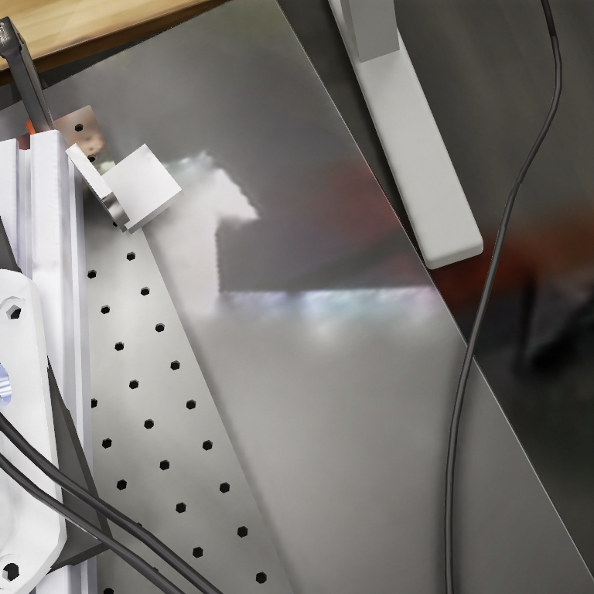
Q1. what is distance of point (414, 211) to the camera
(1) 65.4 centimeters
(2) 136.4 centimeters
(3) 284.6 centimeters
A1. 2

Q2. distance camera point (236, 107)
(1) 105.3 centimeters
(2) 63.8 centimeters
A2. 2

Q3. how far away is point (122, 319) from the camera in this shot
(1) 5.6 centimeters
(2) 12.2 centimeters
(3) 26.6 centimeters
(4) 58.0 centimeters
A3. 4

